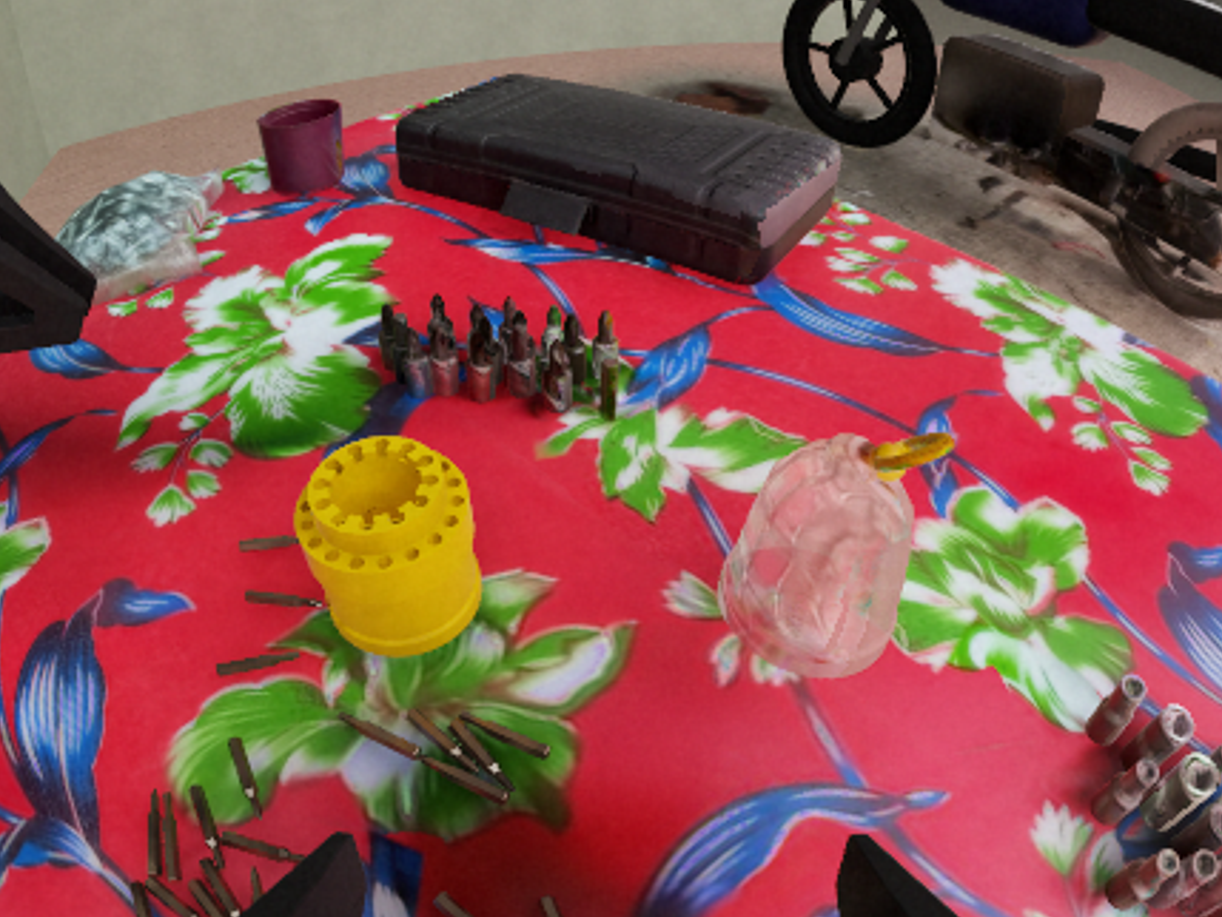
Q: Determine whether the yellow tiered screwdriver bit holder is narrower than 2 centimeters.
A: No
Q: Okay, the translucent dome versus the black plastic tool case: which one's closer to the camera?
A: The translucent dome
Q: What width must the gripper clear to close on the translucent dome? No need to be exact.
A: 5 centimeters
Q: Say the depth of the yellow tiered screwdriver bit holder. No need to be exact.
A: 20 centimeters
